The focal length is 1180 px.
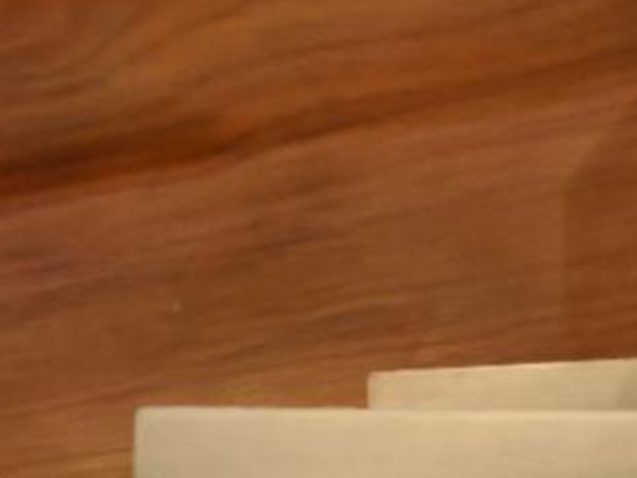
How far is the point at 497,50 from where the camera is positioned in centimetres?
25.1

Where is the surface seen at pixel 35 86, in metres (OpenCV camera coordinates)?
(-0.060, -0.032, 0.251)

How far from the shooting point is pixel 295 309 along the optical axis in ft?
0.80

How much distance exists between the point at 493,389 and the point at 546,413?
0.05 meters

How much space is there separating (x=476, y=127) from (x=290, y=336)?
59 mm

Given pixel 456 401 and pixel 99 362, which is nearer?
pixel 456 401

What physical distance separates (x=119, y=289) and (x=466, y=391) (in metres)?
0.11

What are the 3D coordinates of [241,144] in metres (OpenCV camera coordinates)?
(-0.016, -0.020, 0.249)

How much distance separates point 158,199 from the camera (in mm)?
247

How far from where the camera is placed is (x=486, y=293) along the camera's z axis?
0.24 meters

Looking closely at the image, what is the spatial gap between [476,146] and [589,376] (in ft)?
0.34

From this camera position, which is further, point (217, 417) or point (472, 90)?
point (472, 90)

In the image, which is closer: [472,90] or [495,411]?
[495,411]

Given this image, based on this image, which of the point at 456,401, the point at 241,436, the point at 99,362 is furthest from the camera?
the point at 99,362

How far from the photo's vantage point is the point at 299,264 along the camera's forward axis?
24.5 centimetres

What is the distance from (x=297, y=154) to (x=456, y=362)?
5.5 cm

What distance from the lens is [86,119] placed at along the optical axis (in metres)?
0.25

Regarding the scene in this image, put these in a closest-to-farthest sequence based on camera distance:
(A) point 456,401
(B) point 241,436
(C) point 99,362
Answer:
(B) point 241,436
(A) point 456,401
(C) point 99,362

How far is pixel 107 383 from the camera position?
24.1 centimetres

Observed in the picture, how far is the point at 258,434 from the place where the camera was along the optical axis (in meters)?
0.10

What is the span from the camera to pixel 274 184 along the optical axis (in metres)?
0.25

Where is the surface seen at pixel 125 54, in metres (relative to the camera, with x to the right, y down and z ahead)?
(-0.041, -0.039, 0.252)

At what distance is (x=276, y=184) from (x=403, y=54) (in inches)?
1.54
